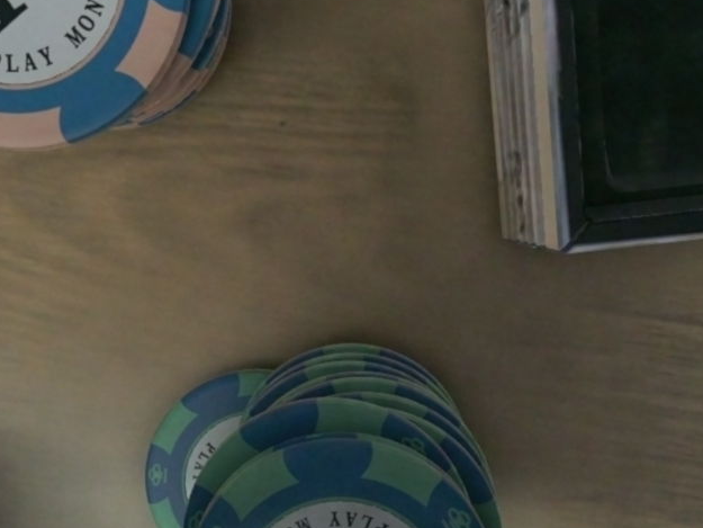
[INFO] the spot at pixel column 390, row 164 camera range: 0.123 m
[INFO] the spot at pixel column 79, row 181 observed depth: 0.122 m
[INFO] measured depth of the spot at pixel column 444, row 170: 0.123 m
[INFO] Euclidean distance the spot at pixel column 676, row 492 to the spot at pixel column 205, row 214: 0.097 m
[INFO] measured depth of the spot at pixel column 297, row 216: 0.123 m
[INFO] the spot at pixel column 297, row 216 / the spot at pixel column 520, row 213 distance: 0.037 m
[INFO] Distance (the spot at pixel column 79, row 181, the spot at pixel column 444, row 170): 0.062 m
